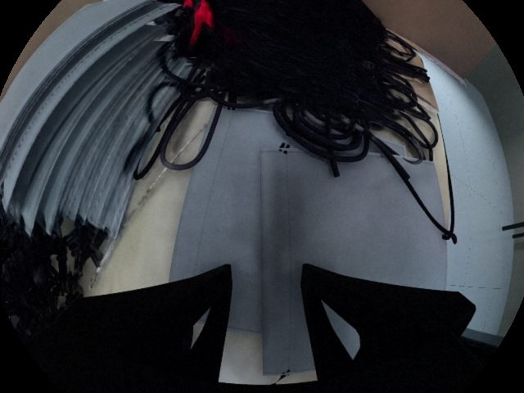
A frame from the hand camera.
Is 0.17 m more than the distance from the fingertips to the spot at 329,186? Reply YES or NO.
YES
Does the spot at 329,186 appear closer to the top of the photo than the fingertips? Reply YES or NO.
YES.
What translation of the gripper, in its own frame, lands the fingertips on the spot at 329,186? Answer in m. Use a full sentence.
Using the gripper's own axes, the move from the fingertips to the spot at 329,186 is 0.042 m right, 0.041 m up and 0.038 m forward.
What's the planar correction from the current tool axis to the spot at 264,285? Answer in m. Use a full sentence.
The sideways and vertical offset from the gripper's axis to the spot at 264,285 is 0.001 m left and 0.015 m down.
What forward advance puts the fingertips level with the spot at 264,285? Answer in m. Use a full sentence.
The gripper's remaining advance to be level with the spot at 264,285 is 0.011 m.
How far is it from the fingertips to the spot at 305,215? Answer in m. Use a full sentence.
From the end effector fingertips to the spot at 305,215 it is 0.045 m.
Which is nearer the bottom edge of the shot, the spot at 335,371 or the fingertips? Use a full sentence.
The spot at 335,371 is nearer the bottom of the shot than the fingertips.
